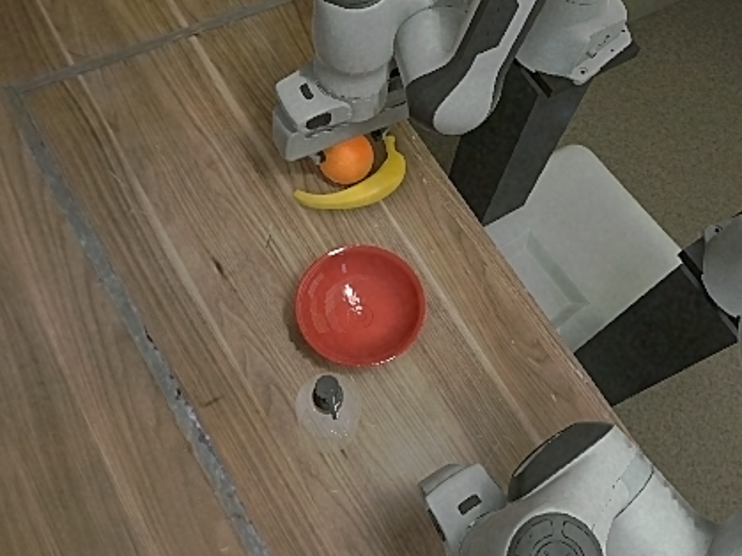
Does the red dish stretch wider than 10 inches? Return JSON.
Answer: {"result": false}
Could you figure out which of the dispenser bottle and the red dish is farther away? Return JSON.
Answer: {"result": "red dish"}
For this image, determine the depth of the banana. (in inches) Return JSON.
Answer: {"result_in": 35.0}
Tell me the distance between the red dish near (355, 314) and the dispenser bottle near (328, 420). (in inches) Return JSON.
Answer: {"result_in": 8.7}
